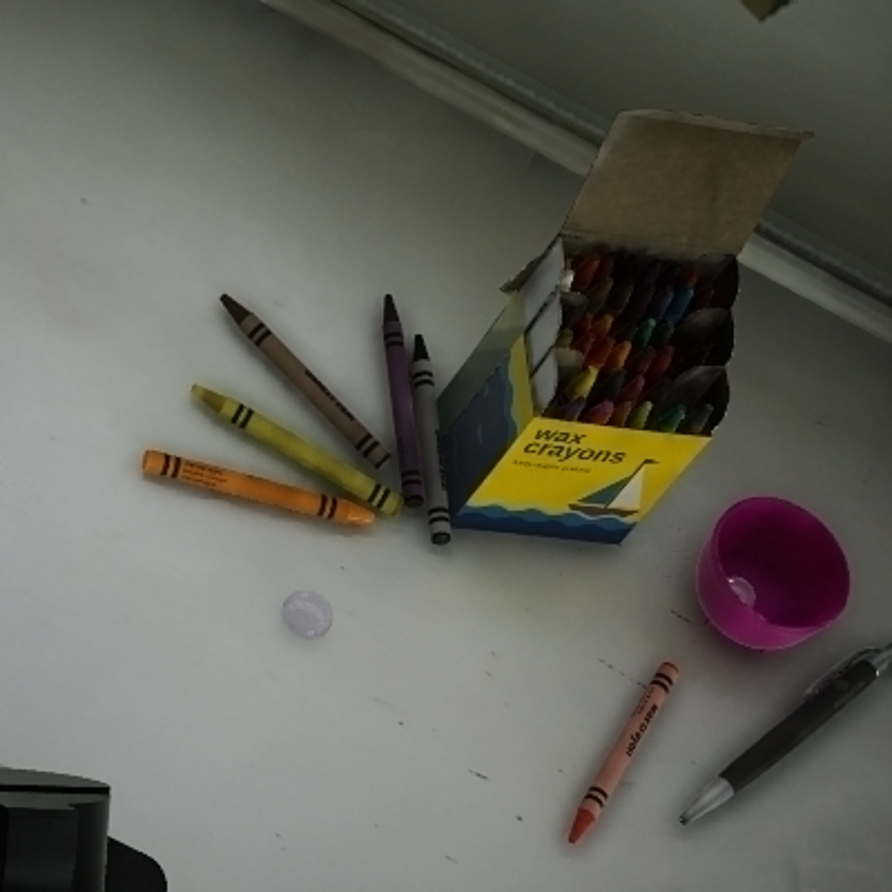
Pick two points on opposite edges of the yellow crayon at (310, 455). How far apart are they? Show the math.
Physical size ≈ 9.2 cm
Opposite edges: (191, 387), (400, 508)
Size in the image = √((400 − 191)² + (508 − 387)²) = 241 px
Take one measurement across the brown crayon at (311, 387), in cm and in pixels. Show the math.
Physical size ≈ 9.3 cm
Opposite edges: (221, 294), (385, 463)
Size in the image = √((385 − 221)² + (463 − 294)²) = 235 px
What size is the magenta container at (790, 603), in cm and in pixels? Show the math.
Physical size ≈ 6.0 cm
Opposite edges: (705, 542), (842, 610)
Size in the image = √((842 − 705)² + (610 − 542)²) = 153 px
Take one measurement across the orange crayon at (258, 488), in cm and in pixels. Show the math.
Physical size ≈ 9.3 cm
Opposite edges: (143, 459), (374, 519)
Size in the image = √((374 − 143)² + (519 − 459)²) = 239 px
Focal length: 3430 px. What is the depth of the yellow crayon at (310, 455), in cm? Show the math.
Depth = focal length × physical size / size in the image = 3430 × 9.2 / 241 = 130.9 cm
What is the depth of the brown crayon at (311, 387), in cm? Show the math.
Depth = focal length × physical size / size in the image = 3430 × 9.3 / 235 = 135.7 cm
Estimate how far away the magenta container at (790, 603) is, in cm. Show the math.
Depth = focal length × physical size / size in the image = 3430 × 6.0 / 153 = 134.5 cm
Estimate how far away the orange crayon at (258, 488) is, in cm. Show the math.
Depth = focal length × physical size / size in the image = 3430 × 9.3 / 239 = 133.5 cm
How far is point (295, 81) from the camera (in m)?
1.42
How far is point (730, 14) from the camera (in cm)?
135.5
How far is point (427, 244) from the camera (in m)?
1.39
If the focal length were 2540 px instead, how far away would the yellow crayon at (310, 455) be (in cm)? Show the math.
Depth = focal length × physical size / size in the image = 2540 × 9.2 / 241 = 97.0 cm
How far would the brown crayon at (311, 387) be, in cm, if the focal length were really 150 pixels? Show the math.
Depth = focal length × physical size / size in the image = 150 × 9.3 / 235 = 5.9 cm
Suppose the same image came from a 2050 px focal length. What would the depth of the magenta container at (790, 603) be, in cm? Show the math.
Depth = focal length × physical size / size in the image = 2050 × 6.0 / 153 = 80.4 cm
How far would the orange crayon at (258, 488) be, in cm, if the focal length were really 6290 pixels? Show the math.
Depth = focal length × physical size / size in the image = 6290 × 9.3 / 239 = 244.8 cm
